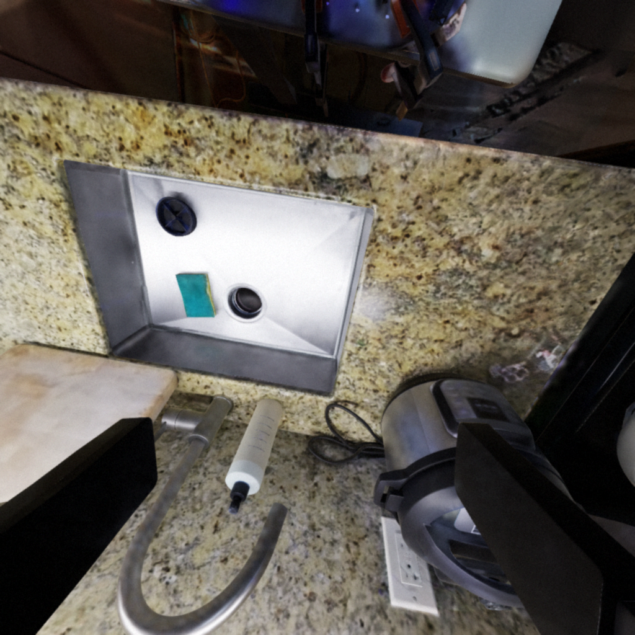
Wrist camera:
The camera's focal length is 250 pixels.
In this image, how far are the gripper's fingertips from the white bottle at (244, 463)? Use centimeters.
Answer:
It measures 42.5cm.
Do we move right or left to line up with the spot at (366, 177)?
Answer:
Right, that's it.
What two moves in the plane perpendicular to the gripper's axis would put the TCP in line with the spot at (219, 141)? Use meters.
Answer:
The alignment correction needed for the spot at (219, 141) in the gripper frame is 0.141m left and 0.253m up.
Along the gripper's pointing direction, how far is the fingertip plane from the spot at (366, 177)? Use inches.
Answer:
12.7in or so.
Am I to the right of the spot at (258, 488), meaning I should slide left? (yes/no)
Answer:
Yes
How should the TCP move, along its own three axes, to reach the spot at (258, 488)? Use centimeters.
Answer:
It's 9.6cm left, 30.0cm down and 30.5cm forward in the gripper's frame.
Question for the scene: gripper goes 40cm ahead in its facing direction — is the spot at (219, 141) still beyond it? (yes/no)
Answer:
No
